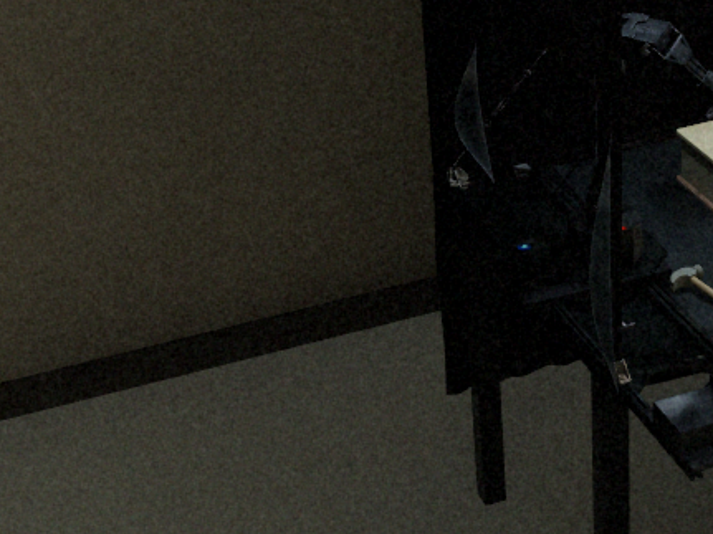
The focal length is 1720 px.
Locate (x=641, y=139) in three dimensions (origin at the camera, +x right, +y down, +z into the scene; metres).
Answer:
(0.570, -0.255, 3.449)

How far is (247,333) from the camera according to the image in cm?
427.6

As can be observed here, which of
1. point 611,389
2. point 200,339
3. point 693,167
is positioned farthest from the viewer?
point 200,339

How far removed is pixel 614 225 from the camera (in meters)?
2.600

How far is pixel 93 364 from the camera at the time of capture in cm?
417.8

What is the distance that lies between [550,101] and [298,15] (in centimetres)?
80.8

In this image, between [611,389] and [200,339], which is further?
[200,339]

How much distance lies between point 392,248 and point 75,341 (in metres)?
0.819

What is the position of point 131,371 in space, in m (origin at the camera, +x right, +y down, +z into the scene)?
(-0.553, 0.257, 4.220)

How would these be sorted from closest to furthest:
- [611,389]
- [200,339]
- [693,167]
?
[611,389]
[693,167]
[200,339]

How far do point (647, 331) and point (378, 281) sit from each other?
1538 mm

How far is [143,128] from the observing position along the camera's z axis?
3948mm

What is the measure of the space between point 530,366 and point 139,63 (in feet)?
3.625

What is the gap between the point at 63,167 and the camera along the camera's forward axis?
3.931 metres

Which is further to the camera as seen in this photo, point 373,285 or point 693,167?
point 373,285

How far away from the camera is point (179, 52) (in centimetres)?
389.3

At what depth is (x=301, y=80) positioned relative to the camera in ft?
13.190

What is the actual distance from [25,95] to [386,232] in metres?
0.972

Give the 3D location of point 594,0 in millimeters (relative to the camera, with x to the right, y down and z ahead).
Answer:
(455, -507, 3299)

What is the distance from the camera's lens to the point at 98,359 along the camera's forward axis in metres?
4.183

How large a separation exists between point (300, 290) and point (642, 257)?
142.7cm

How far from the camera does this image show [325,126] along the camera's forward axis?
13.433ft
